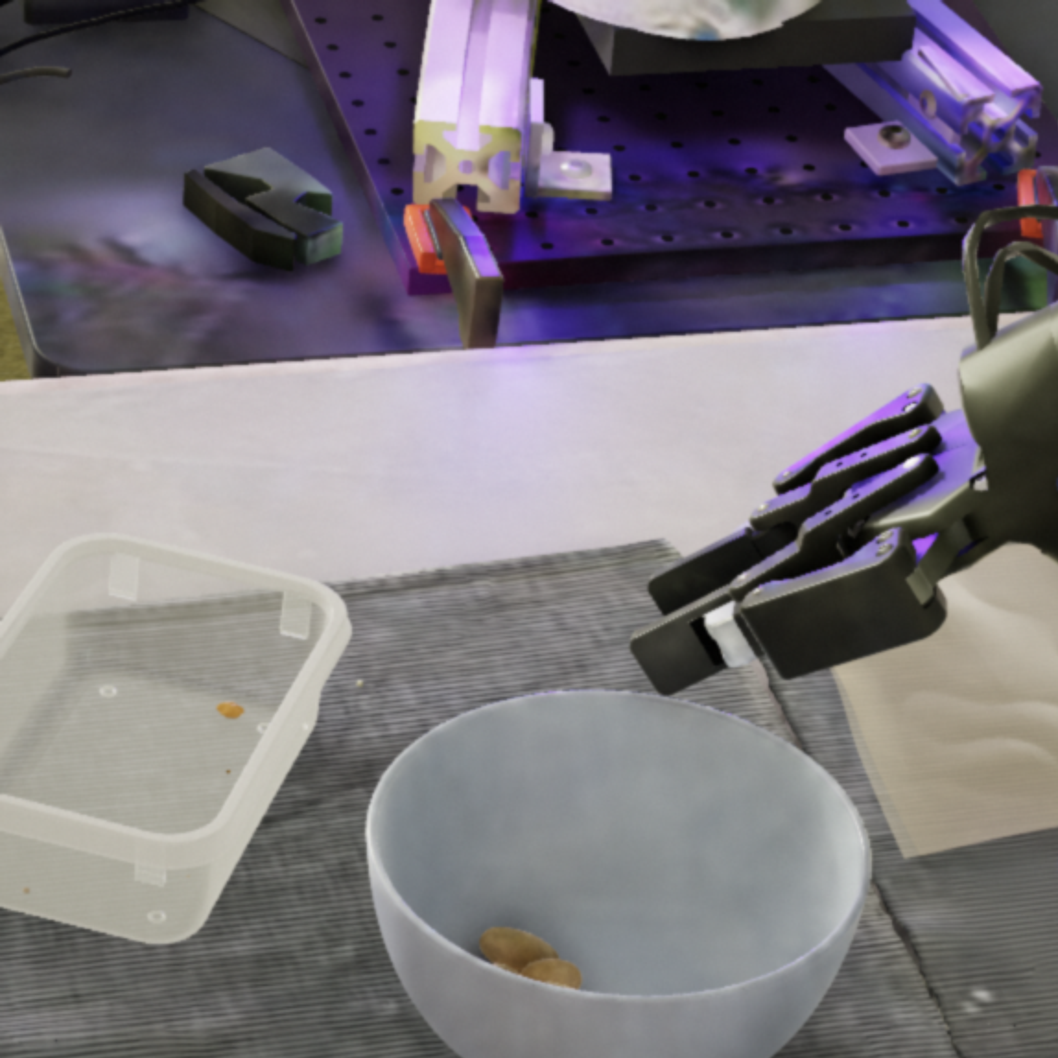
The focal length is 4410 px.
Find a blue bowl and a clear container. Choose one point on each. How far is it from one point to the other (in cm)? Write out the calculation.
Blue bowl: pixel (467, 832), depth: about 136.2 cm
Clear container: pixel (148, 764), depth: about 143.6 cm
Gap across the image: about 10.7 cm
Depth gap = 143.6 - 136.2 = 7.4 cm
Straight-line distance = sqrt(gap across the image^2 + depth gap^2) = sqrt(10.7^2 + 7.4^2) = 13.0 cm
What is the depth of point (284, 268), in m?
1.749
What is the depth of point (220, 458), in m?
1.597
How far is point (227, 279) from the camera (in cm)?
174.2
